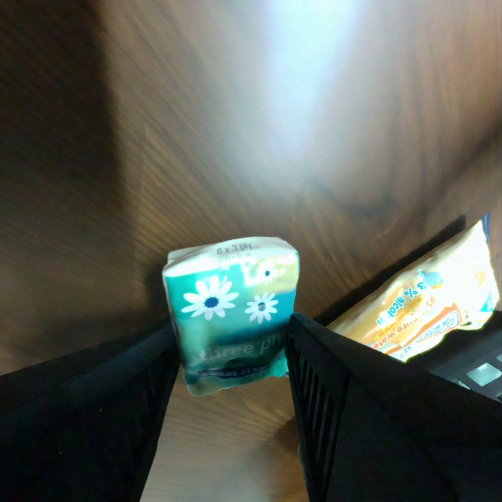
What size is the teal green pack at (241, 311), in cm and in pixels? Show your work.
True size: about 5.0 cm
Edges: (172, 326), (293, 301)
Apparent size = sqrt((293 - 172)^2 + (326 - 301)^2) = 124 px
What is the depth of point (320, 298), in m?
0.164
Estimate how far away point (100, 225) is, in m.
0.099
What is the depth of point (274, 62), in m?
0.087
